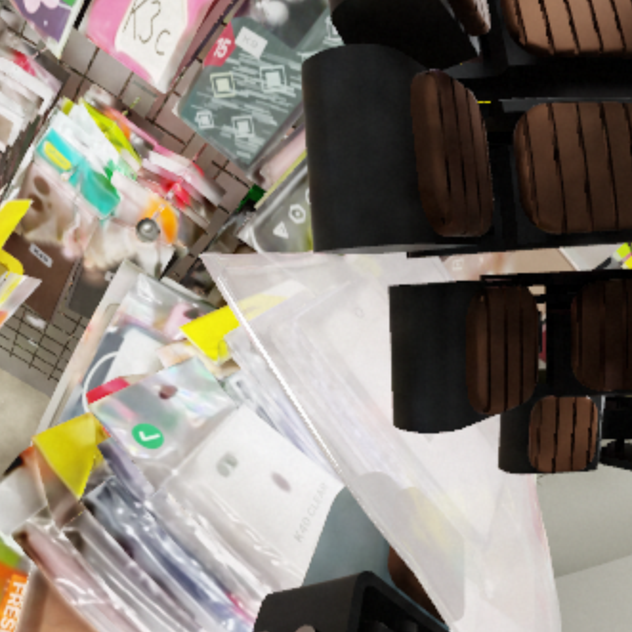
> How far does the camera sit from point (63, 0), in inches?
Around 13.4 inches.
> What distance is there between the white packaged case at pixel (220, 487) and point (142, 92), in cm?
Around 47.2 centimetres.
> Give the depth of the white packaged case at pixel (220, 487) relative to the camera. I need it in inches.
Around 8.1 inches.
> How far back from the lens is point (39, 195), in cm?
Around 44.1 centimetres.
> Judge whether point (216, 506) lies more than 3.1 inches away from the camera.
Yes.
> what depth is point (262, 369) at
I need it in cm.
Around 28.4 centimetres.
